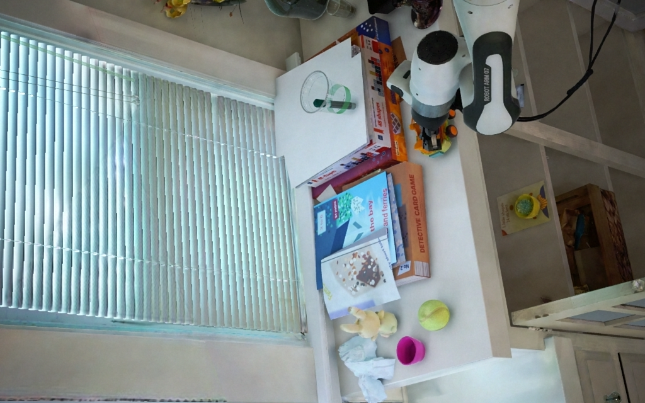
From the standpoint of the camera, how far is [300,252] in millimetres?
2055

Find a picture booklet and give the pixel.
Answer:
(365,277)

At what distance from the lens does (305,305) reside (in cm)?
200.7

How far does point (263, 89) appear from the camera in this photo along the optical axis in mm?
2109

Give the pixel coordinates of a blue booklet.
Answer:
[344, 225]

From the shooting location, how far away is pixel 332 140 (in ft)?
6.364

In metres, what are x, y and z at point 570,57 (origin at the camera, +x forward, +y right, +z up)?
(2.440, 0.709, 0.410)

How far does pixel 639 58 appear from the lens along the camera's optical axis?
103.05 inches

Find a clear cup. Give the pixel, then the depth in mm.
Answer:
(316,82), 1885 mm

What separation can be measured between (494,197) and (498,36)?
93.8 centimetres

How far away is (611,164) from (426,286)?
790 millimetres

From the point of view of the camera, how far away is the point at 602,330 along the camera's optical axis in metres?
1.920

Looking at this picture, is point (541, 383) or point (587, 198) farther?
point (587, 198)

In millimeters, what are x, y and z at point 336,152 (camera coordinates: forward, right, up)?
(1923, 30, 111)

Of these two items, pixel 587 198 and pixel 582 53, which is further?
pixel 582 53

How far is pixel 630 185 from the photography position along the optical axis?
100.49 inches

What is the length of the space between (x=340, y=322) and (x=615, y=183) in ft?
3.555

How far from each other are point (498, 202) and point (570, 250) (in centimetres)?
26.1

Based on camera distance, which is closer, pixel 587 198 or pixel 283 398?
pixel 283 398

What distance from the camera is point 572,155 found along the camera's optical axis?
7.823 ft
